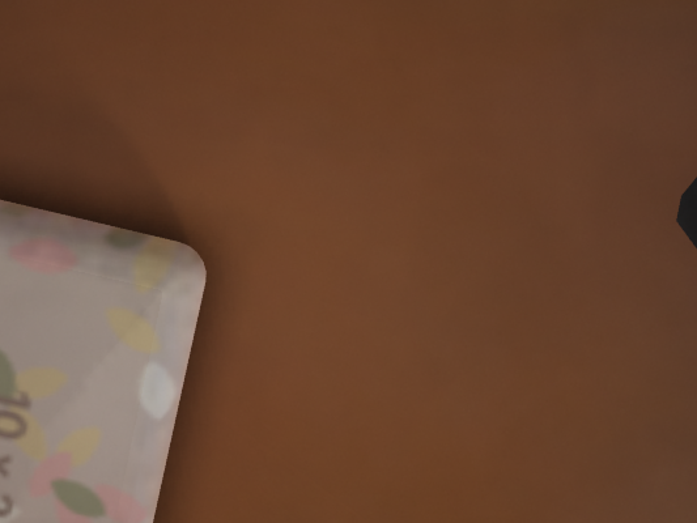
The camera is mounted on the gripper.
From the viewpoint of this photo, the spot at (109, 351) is 7 in away.
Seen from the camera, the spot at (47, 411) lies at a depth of 7 in.
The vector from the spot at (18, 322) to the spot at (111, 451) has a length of 1 in.
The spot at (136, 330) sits 7 in from the camera.
